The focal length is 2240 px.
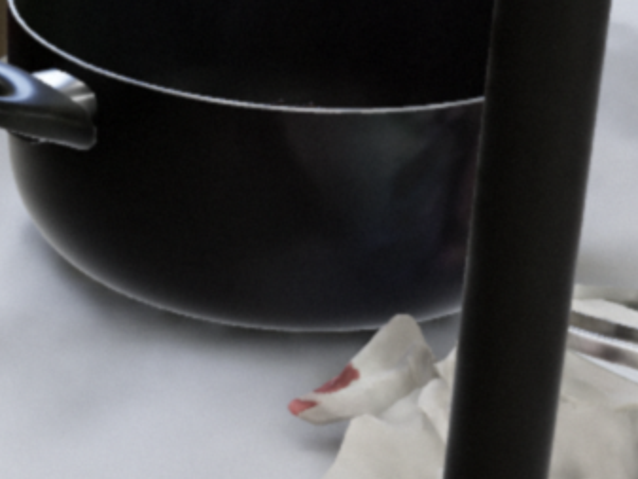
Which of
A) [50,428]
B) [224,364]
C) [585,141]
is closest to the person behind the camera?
[585,141]

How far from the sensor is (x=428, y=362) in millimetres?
854

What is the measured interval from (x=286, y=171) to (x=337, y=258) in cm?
4.2

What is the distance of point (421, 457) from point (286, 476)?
48 mm

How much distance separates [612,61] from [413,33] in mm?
191

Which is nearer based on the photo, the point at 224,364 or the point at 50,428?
the point at 50,428

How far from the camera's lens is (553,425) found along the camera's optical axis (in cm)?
57.1

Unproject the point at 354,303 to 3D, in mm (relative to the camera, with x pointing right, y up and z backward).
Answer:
(14, -25, -874)

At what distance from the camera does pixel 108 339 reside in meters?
0.883

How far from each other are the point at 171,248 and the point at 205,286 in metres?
0.020

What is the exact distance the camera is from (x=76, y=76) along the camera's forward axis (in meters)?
0.860

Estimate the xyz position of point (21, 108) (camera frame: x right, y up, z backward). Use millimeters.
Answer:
(-107, 47, -807)

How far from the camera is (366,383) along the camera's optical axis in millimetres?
816

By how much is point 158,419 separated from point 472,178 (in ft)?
0.504

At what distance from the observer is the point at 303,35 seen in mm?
1072

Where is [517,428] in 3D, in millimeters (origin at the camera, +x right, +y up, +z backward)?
(50, -47, -563)

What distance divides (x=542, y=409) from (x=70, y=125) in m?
0.306

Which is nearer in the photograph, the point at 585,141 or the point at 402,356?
the point at 585,141

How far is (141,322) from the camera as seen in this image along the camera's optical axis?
0.897 metres

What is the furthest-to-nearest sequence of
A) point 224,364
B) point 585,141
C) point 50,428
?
point 224,364 → point 50,428 → point 585,141

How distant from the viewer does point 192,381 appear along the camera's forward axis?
33.76 inches

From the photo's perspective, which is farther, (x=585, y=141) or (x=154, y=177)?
(x=154, y=177)

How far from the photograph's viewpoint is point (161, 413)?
2.736 ft
